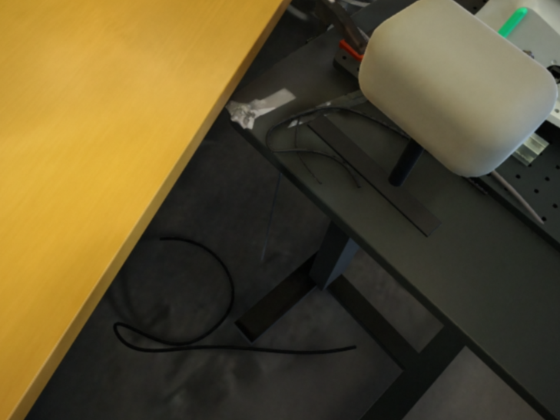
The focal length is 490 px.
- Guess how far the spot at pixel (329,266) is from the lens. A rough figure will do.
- 127 cm.
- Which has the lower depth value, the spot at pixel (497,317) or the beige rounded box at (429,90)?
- The beige rounded box at (429,90).
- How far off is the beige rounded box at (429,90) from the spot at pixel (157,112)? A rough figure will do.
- 28 cm.
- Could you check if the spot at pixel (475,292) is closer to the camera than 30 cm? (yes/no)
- No.
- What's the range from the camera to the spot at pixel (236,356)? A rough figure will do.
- 138 cm.
